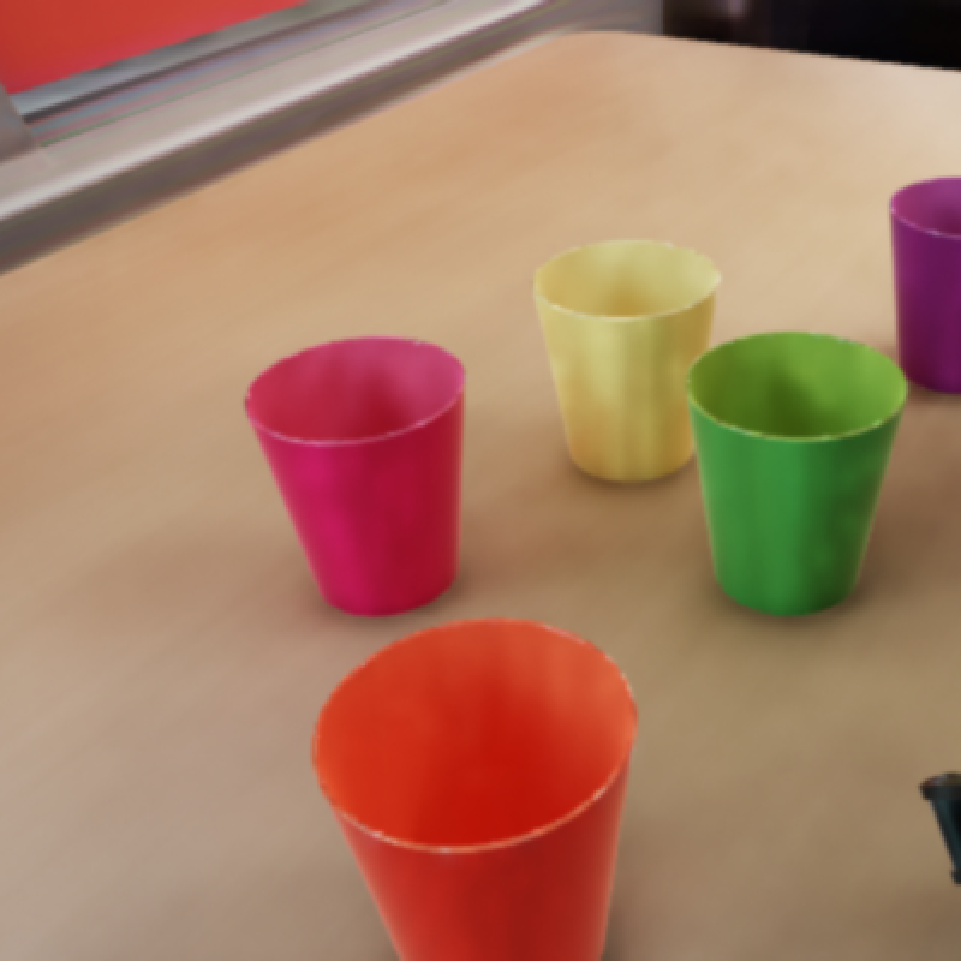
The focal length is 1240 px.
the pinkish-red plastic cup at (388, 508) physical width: 6.3 cm
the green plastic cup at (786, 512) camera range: 40.7 cm
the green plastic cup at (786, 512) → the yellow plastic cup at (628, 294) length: 16.3 cm
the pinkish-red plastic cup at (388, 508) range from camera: 41.4 cm
